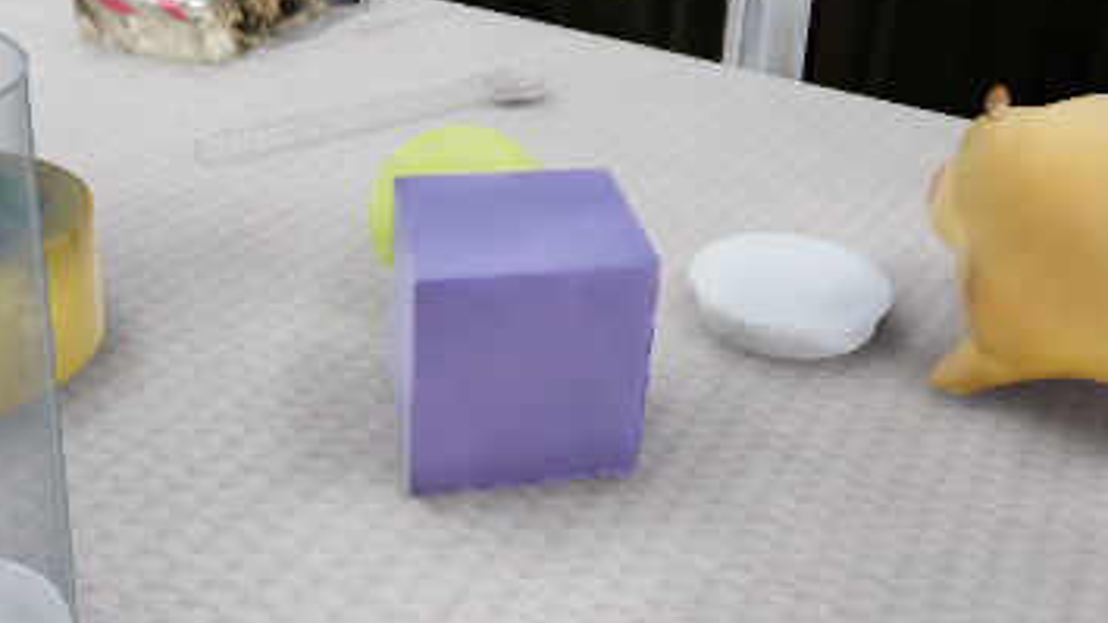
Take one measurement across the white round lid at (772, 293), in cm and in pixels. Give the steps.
Real span ≈ 7.3 cm
Opposite edges: (691, 284), (888, 306)
Apparent span = √((888 − 691)² + (306 − 284)²) = 198 px
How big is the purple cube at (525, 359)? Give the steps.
Real span ≈ 9.6 cm
Opposite edges: (525, 172), (525, 484)
Apparent span = 484 − 172 = 312 px
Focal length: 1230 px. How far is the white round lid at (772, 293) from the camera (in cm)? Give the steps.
Depth = focal length × real span ÷ apparent span = 1230 × 7.3 ÷ 198 = 45.3 cm
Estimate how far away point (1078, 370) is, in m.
0.413
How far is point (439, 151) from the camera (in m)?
0.424
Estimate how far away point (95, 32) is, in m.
0.652
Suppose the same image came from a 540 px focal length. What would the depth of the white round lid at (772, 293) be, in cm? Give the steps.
Depth = focal length × real span ÷ apparent span = 540 × 7.3 ÷ 198 = 19.9 cm
